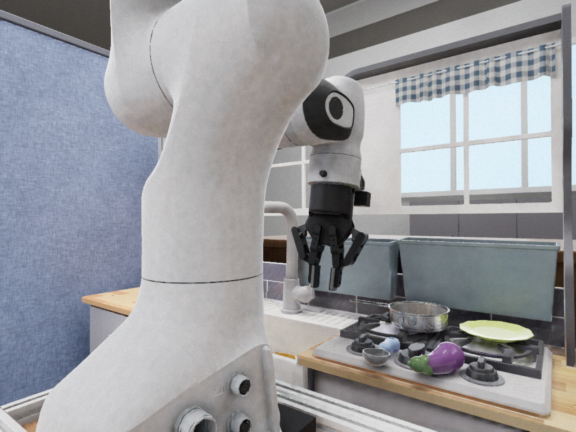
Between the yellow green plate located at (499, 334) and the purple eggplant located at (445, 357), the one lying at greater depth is the yellow green plate.
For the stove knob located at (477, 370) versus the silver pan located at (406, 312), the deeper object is the silver pan.
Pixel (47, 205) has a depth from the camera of 37 in.
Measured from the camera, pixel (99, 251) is 41 in away.
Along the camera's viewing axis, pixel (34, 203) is 36 in out.
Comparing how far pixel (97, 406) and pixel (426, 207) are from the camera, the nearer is pixel (97, 406).
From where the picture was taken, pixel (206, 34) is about 10 in away.
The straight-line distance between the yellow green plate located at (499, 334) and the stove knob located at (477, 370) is 5 in.
